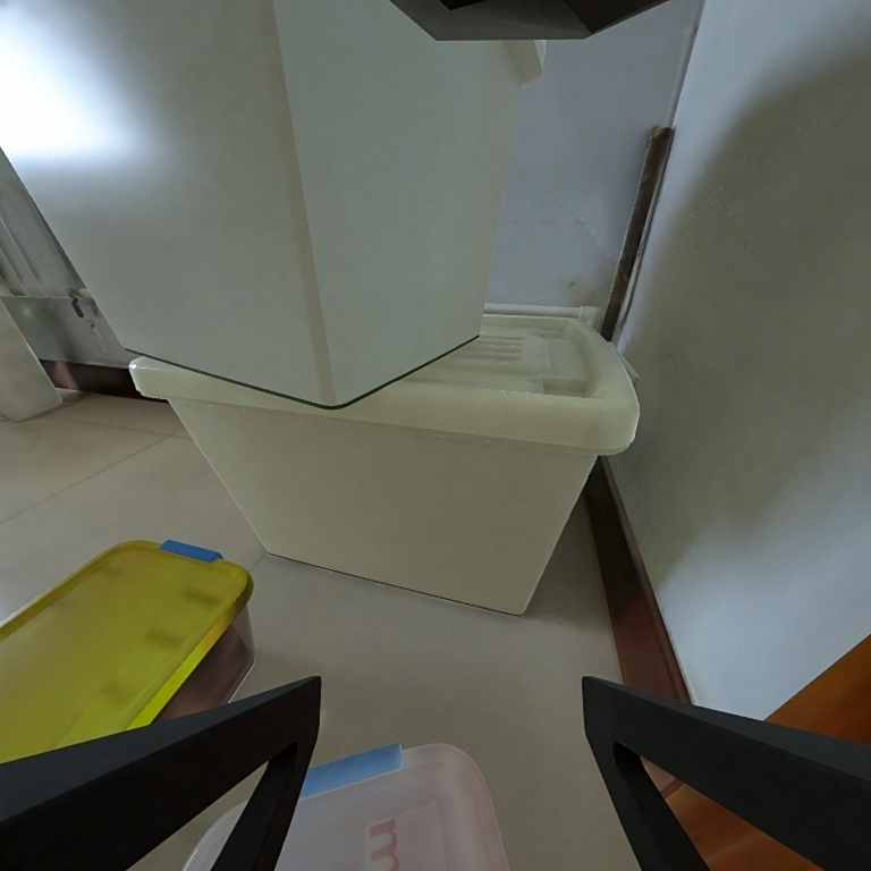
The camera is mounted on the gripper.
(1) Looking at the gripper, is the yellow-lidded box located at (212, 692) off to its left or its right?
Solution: left
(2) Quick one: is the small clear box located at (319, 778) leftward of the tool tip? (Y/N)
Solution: Y
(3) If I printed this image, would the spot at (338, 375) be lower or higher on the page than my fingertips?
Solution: higher
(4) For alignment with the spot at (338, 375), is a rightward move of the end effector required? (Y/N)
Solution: N
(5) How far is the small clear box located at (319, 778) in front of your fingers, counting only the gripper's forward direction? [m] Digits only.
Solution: 0.163
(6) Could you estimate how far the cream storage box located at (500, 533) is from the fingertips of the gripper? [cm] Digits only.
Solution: 32.1
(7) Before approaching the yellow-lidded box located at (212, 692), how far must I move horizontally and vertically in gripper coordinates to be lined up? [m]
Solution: 0.256 left, 0.177 down
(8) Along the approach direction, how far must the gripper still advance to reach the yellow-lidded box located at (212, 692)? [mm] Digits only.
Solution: 303
